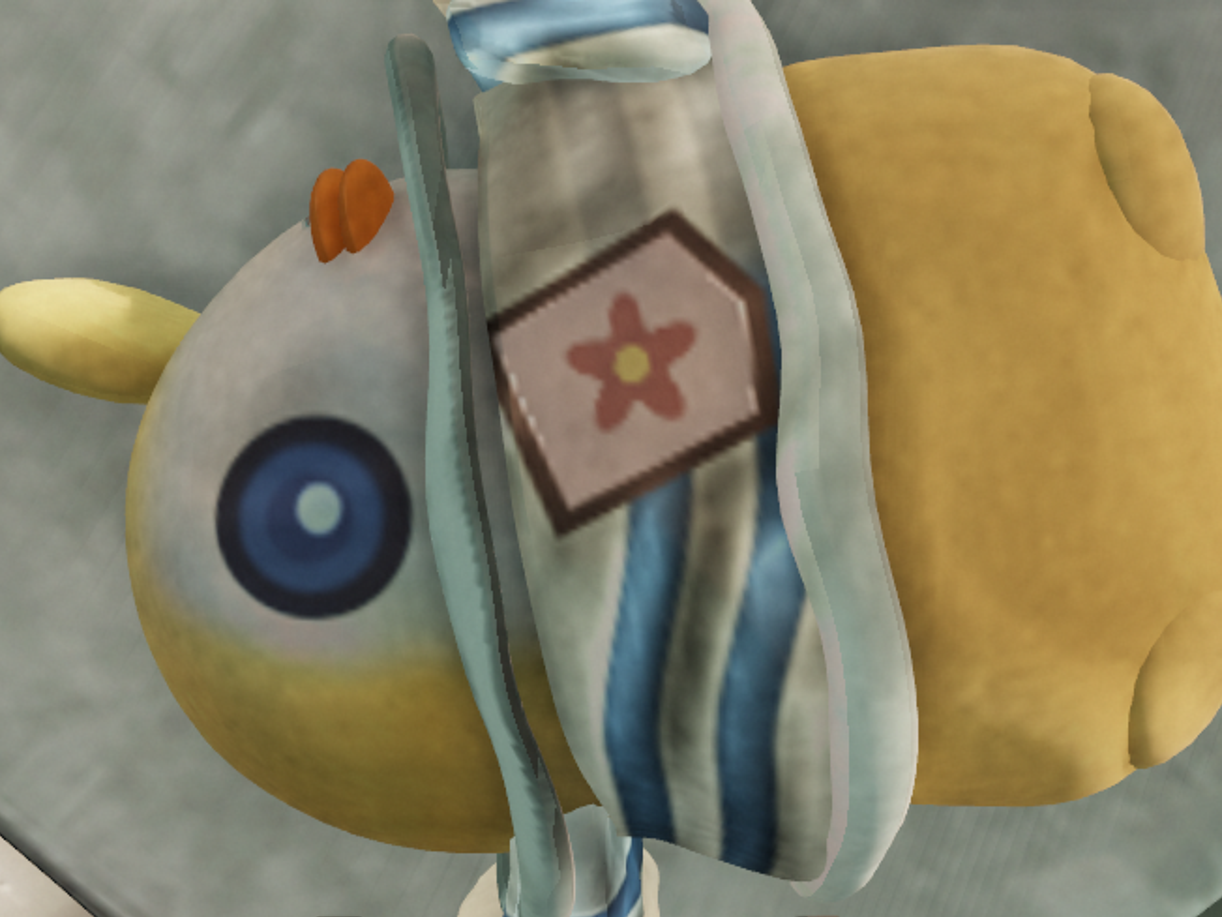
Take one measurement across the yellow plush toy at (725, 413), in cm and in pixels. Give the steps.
Physical span ≈ 13.6 cm
Edges: (155, 661), (1202, 206)
Span in pixels = sqrt((1202 - 155)^2 + (661 - 206)^2) = 1142 px
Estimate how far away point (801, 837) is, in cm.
13.7
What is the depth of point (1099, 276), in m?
0.123
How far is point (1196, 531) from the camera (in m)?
0.133
